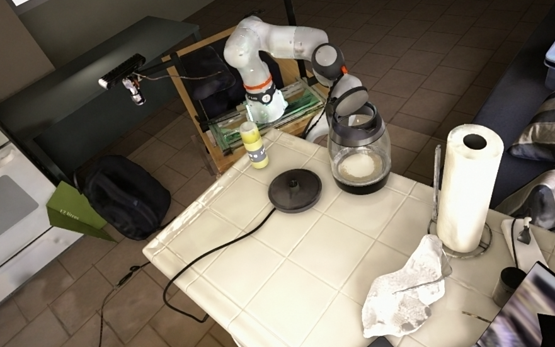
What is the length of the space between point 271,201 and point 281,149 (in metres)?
0.229

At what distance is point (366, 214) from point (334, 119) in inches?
9.99

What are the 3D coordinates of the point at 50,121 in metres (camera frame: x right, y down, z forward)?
(-1.267, -0.292, 2.065)

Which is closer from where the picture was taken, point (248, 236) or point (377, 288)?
point (377, 288)

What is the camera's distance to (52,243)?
2297mm

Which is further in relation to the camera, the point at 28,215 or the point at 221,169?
the point at 28,215

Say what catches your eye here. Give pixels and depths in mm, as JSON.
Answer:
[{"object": "paper towel stand", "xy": [437, 168], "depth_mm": 776}, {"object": "white paper towel roll", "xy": [467, 162], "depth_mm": 634}, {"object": "glass electric kettle", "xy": [369, 171], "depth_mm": 919}, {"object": "white plastic bag", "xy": [406, 307], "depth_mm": 719}, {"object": "backpack", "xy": [136, 201], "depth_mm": 2235}]

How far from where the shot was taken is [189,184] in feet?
8.407

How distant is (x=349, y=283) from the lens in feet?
2.729

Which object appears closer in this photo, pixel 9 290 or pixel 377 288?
pixel 377 288

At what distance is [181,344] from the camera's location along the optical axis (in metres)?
1.802

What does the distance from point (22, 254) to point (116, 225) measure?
1.861ft

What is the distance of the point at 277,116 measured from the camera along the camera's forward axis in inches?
60.71

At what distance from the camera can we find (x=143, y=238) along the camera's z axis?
90.00 inches

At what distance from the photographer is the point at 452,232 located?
786 millimetres

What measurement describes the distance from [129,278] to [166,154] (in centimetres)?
103.7

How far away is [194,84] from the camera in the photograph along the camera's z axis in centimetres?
159.3

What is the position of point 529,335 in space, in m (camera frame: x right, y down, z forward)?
(0.386, 0.248, 0.586)
